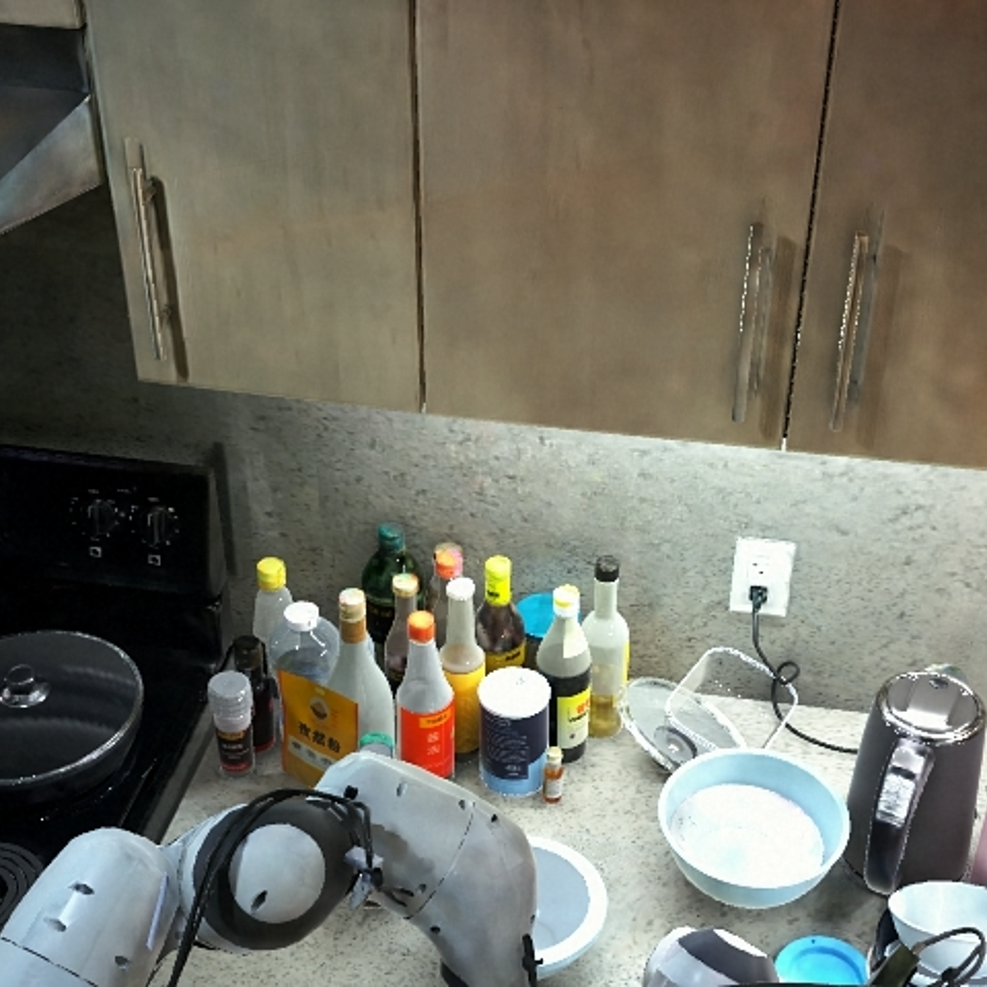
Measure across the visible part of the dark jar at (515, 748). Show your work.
True size ≈ 16.0 cm
Opposite edges: (515, 668), (515, 797)
Size in the image = 797 - 668 = 129 px
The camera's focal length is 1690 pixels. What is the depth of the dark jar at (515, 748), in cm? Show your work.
Depth = focal length * true size / size in the image = 1690 * 16.0 / 129 = 209.6 cm
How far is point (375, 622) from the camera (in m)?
2.181
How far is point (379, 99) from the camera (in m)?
1.525
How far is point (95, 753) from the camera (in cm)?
194.0
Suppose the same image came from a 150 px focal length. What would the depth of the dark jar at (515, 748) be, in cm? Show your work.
Depth = focal length * true size / size in the image = 150 * 16.0 / 129 = 18.6 cm
